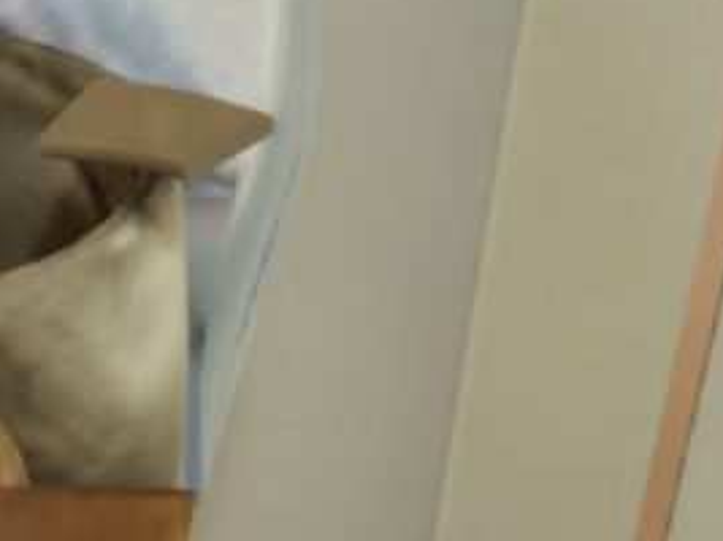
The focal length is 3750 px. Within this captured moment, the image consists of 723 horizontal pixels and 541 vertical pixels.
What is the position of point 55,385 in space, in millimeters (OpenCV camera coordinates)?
(-42, 16, 519)

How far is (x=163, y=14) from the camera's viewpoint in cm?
55.5

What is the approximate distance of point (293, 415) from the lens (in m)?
0.96

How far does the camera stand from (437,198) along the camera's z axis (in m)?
0.91

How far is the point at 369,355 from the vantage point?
94.4 cm

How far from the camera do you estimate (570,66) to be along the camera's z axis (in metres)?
0.87

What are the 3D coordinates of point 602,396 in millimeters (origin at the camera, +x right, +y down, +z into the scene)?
(60, 31, 933)

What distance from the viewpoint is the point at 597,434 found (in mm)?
942

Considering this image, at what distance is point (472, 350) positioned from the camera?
0.94 meters

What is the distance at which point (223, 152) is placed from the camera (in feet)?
1.58

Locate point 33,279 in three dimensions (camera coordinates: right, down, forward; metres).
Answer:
(-0.044, 0.001, 0.502)

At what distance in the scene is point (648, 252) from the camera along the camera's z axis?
35.31 inches
